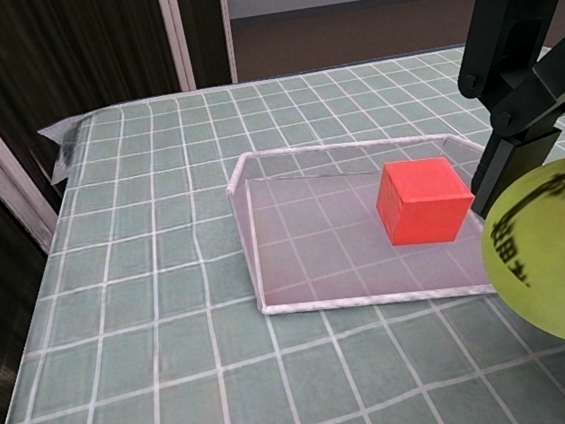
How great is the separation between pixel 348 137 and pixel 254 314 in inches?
9.82

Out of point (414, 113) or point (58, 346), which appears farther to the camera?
point (414, 113)

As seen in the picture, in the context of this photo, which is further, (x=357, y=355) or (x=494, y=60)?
(x=357, y=355)

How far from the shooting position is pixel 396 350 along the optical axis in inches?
8.84

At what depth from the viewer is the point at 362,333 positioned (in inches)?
9.21

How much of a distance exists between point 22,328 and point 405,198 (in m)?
0.59

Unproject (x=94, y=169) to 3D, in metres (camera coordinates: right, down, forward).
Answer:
(-0.211, -0.048, 0.390)

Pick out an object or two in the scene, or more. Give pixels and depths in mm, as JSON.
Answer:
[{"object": "red cube", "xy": [432, 206], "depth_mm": 257}]

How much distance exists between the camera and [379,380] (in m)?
0.21

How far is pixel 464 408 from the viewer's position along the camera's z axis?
199mm

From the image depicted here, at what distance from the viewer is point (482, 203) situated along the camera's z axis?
0.15 m

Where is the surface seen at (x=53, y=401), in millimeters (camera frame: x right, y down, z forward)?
(-141, 117, 209)

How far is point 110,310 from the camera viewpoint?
255mm

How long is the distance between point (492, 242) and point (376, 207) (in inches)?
7.37

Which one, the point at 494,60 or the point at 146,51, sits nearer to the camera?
the point at 494,60

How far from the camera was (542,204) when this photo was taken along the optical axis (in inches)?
4.52

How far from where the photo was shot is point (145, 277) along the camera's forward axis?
0.906ft
